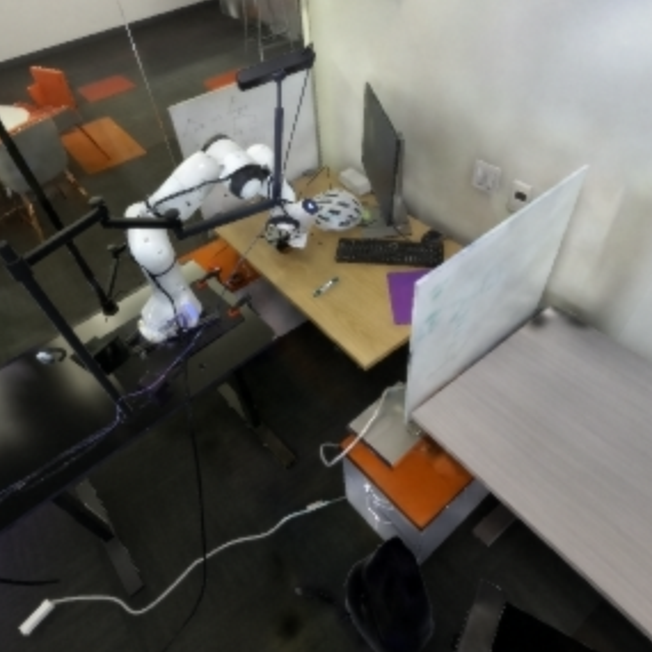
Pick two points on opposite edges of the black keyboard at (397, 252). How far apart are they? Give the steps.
True size ≈ 44.4 cm
Edge pixels: (336, 250), (443, 255)
Apparent size = √((443 - 336)² + (255 - 250)²) = 107 px
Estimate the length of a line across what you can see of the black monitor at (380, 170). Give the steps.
True size ≈ 58.1 cm
Edge pixels: (375, 92), (386, 237)
Apparent size = √((386 - 375)² + (237 - 92)²) = 145 px
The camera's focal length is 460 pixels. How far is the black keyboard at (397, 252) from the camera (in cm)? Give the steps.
Depth = focal length × true size / apparent size = 460 × 44.4 / 107 = 190.9 cm
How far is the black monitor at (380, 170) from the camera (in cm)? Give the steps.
Depth = focal length × true size / apparent size = 460 × 58.1 / 145 = 184.3 cm
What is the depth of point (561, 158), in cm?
147.5
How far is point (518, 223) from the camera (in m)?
1.230
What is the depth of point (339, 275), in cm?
190.5
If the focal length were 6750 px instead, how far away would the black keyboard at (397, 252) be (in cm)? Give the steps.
Depth = focal length × true size / apparent size = 6750 × 44.4 / 107 = 2800.9 cm
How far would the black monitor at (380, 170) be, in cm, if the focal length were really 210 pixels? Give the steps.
Depth = focal length × true size / apparent size = 210 × 58.1 / 145 = 84.1 cm
